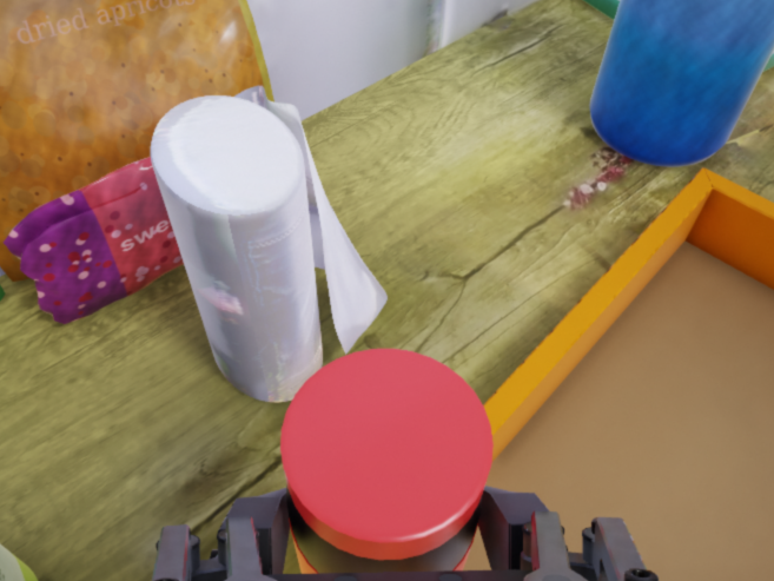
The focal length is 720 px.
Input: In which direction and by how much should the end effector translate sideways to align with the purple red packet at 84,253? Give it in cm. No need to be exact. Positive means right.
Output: -16
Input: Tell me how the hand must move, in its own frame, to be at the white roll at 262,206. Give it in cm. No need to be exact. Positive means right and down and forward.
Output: (-5, -10, 6)
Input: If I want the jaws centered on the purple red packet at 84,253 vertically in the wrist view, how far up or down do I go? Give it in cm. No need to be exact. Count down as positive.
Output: -8
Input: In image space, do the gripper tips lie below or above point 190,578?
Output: above
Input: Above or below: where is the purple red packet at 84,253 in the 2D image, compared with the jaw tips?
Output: above
